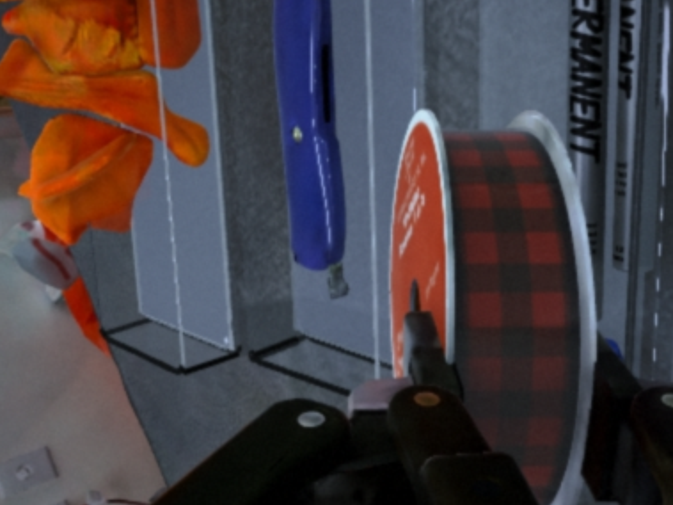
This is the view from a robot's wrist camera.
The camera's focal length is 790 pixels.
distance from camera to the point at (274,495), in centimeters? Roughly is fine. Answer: Close to 10 cm.
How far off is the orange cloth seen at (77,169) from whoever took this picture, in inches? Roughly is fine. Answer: Close to 13 in.
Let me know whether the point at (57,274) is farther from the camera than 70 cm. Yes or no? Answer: Yes
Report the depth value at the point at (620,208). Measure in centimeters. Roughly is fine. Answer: Roughly 25 cm from the viewpoint.
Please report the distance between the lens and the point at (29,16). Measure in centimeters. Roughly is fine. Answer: It's roughly 30 cm from the lens.
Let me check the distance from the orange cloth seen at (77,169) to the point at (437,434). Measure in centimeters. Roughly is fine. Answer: Around 25 cm, point to point.
